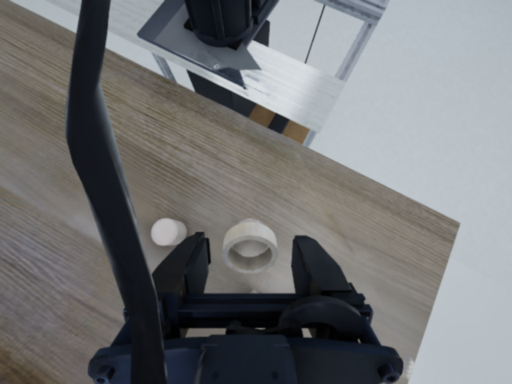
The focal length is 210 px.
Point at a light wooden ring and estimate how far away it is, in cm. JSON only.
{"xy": [241, 230], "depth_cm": 15.0}
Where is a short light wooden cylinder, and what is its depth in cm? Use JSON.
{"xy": [173, 228], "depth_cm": 22.5}
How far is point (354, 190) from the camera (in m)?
0.266
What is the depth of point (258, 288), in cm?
24.0
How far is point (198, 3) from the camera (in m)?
0.252
